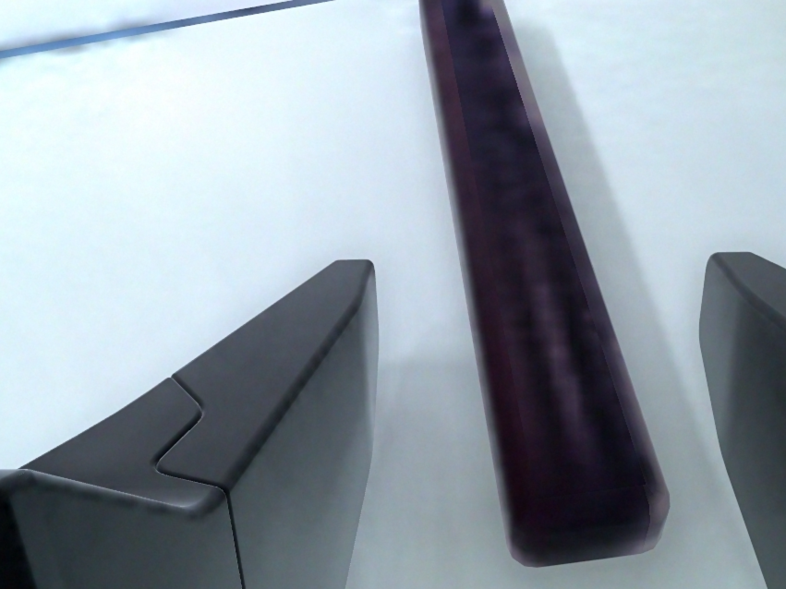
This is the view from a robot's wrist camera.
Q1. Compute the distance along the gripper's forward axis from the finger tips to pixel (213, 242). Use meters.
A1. 0.018 m

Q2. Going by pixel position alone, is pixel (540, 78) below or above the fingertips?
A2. above

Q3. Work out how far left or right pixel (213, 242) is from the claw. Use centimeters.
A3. 3.9 cm to the left

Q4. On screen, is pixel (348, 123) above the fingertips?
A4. yes

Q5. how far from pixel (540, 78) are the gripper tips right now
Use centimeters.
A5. 4.7 cm

